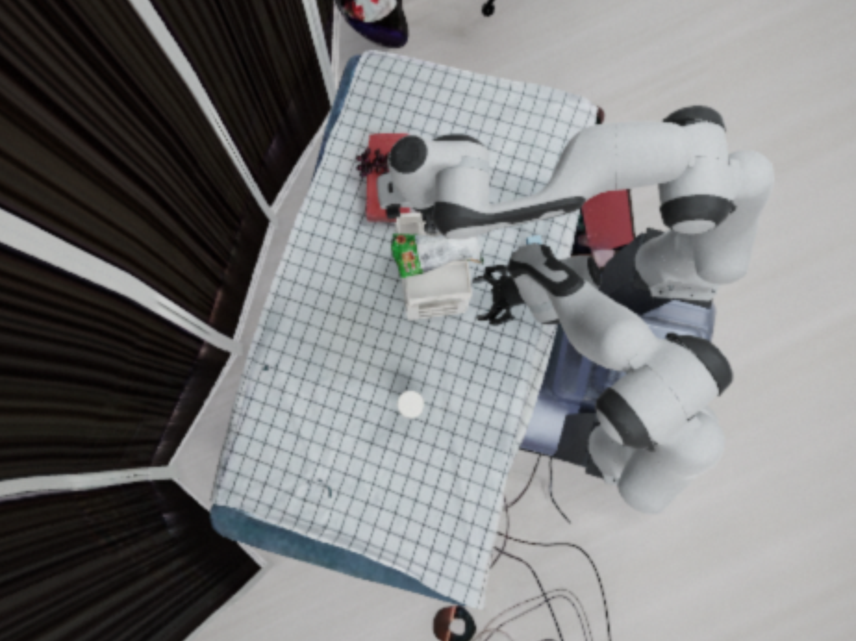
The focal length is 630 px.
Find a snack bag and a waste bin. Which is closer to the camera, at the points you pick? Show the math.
Snack bag: pixel (408, 260), depth ≈ 145.0 cm
Waste bin: pixel (360, 2), depth ≈ 233.8 cm
Compare the depths: 145.0 < 233.8
Closer to the camera: snack bag
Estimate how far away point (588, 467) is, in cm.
160.0
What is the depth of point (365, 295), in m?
1.715
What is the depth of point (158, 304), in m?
1.539
